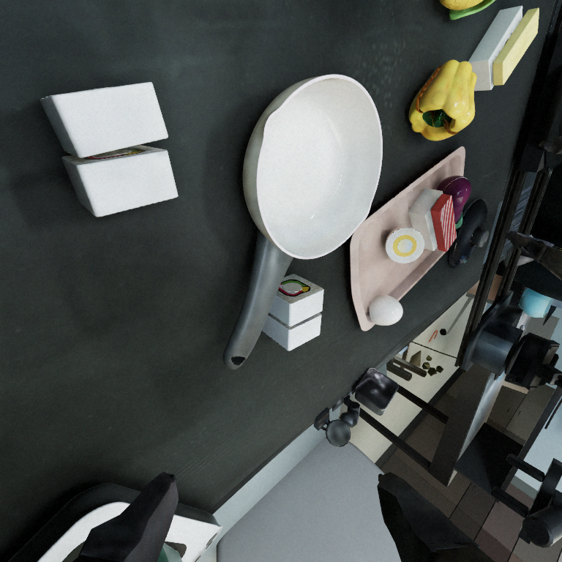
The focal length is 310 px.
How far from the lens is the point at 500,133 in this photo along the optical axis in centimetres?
45.6

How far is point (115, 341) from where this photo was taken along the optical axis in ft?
0.63

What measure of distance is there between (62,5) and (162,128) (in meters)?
0.06

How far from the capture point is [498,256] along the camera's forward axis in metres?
0.62

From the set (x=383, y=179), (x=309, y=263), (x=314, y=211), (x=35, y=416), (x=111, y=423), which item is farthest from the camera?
(x=383, y=179)

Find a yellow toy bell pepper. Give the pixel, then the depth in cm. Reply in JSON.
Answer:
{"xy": [451, 92], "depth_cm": 26.3}

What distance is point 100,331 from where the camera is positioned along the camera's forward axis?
0.602 feet

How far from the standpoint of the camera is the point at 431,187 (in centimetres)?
37.4

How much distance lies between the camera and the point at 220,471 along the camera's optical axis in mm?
311

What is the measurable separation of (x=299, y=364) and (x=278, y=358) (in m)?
0.04

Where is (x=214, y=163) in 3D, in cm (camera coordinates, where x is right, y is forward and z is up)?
(-4.1, 19.1, 7.2)

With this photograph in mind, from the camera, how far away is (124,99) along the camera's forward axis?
0.12 m

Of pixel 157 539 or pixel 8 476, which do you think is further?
pixel 8 476

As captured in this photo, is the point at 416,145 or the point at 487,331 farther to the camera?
the point at 487,331

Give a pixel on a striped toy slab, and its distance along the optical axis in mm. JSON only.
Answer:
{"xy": [441, 230], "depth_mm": 358}

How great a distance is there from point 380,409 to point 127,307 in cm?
35.1

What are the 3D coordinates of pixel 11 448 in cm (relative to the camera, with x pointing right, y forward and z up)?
(-15.1, 17.5, -9.4)

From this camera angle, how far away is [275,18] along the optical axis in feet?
0.60

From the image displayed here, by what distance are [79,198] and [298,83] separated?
13.3cm

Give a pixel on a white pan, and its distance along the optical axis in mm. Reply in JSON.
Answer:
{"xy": [308, 127], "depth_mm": 223}
